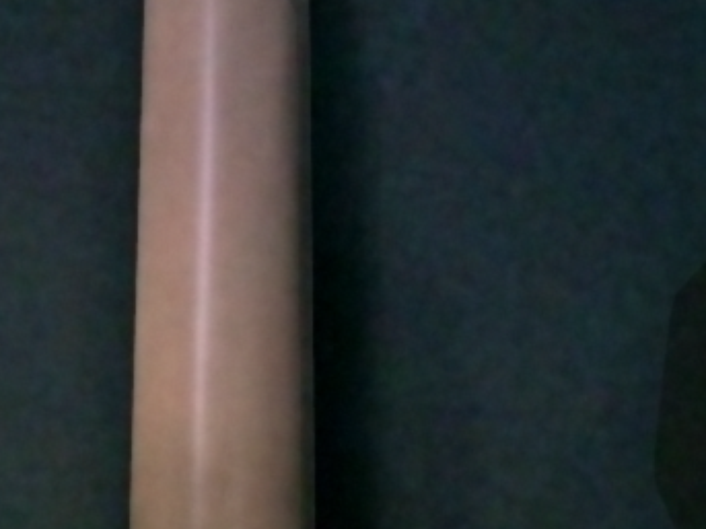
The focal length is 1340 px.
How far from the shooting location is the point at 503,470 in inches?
4.06

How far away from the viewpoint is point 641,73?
111mm

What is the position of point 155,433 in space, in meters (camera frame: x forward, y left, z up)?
(0.088, 0.013, -0.011)

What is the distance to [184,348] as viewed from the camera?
88mm

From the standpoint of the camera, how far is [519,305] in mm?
106

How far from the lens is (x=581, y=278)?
10.7 centimetres

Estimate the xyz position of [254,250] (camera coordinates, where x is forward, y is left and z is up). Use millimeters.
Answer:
(90, 7, 1)

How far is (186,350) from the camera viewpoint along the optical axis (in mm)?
88

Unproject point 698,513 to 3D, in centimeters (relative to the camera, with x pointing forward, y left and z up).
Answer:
(6.9, -1.7, -1.3)

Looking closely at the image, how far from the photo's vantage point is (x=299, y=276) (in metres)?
0.092

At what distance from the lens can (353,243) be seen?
107mm

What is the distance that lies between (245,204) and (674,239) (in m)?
0.037

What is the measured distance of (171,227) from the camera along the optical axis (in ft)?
0.296

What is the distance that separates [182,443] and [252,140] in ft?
0.069
